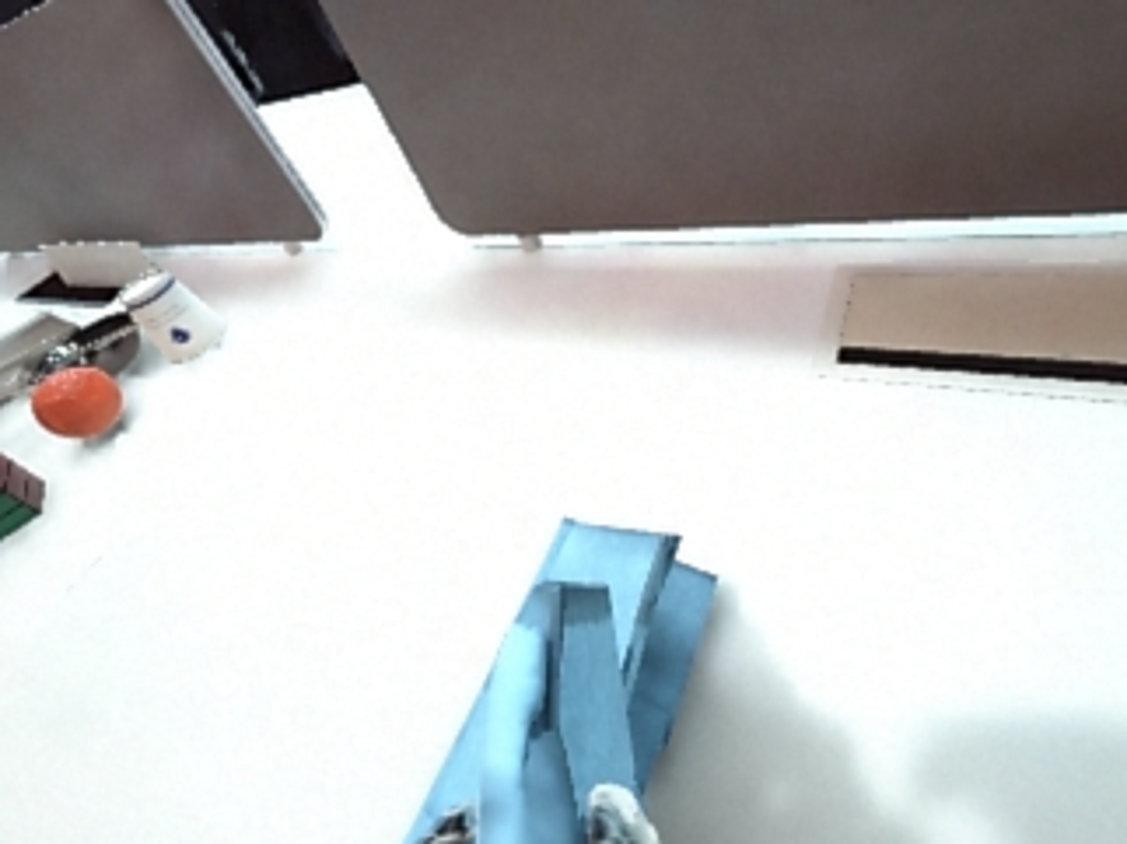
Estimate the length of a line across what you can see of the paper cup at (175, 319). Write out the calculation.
True span ≈ 10.6 cm
Opposite edges: (136, 280), (205, 349)
Apparent span = √((205 - 136)² + (349 - 280)²) = 98 px
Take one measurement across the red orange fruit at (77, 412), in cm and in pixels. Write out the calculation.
True span ≈ 7.2 cm
Opposite edges: (77, 368), (77, 440)
Apparent span = 440 - 368 = 72 px
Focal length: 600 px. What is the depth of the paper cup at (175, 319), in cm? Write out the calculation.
Depth = focal length × true span / apparent span = 600 × 10.6 / 98 = 64.9 cm
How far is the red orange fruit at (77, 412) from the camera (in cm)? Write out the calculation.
Depth = focal length × true span / apparent span = 600 × 7.2 / 72 = 60.0 cm
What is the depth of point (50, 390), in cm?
58.4
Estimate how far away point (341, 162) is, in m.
1.061
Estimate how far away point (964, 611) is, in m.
0.268
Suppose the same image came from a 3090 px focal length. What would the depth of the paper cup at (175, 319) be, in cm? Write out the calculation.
Depth = focal length × true span / apparent span = 3090 × 10.6 / 98 = 334.2 cm
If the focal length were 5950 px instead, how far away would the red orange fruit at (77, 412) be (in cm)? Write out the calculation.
Depth = focal length × true span / apparent span = 5950 × 7.2 / 72 = 595.0 cm
